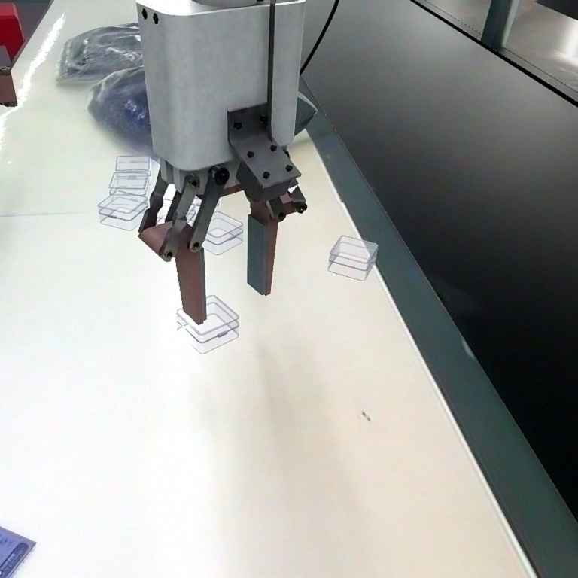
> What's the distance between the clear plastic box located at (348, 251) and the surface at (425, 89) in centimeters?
about 59.9 centimeters
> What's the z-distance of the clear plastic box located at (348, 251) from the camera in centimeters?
about 54.2 centimeters
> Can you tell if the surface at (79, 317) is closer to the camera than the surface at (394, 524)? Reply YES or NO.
NO
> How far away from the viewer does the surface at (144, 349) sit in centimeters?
about 45.2 centimeters
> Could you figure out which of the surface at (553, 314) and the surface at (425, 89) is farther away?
the surface at (425, 89)
